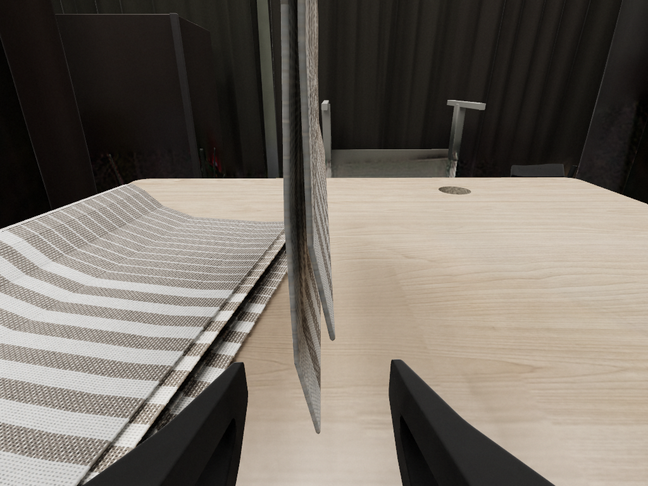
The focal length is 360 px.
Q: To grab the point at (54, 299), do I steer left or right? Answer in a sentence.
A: To bring the tool in line with the point at (54, 299), nudge it left.
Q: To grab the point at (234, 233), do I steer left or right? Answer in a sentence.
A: To bring the tool in line with the point at (234, 233), nudge it left.
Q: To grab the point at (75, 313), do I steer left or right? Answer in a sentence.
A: To bring the tool in line with the point at (75, 313), nudge it left.
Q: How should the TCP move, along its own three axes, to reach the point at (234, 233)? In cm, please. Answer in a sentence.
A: In the end effector's frame, the offset from the fingertips to the point at (234, 233) is 9.0 centimeters left, 6.5 centimeters down and 26.6 centimeters forward.
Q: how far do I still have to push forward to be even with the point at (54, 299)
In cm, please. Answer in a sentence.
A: In the gripper's forward direction, the gap from the tips to the point at (54, 299) measures 13.9 centimeters.
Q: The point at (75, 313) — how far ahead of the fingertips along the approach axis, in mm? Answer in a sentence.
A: Ignoring sideways offset, the point at (75, 313) is ahead of the fingertips along the gripper's pointing direction by 123 millimeters.
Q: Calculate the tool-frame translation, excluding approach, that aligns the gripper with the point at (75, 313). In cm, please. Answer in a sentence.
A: The sideways and vertical offset from the gripper's axis to the point at (75, 313) is 16.6 centimeters left and 6.4 centimeters down.
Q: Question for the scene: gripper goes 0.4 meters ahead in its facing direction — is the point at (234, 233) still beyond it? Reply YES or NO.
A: NO.
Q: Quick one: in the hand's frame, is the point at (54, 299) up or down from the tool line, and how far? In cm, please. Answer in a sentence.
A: For the arm to point straight at the point at (54, 299), its up/down shift in the gripper's frame is 6.2 centimeters down.
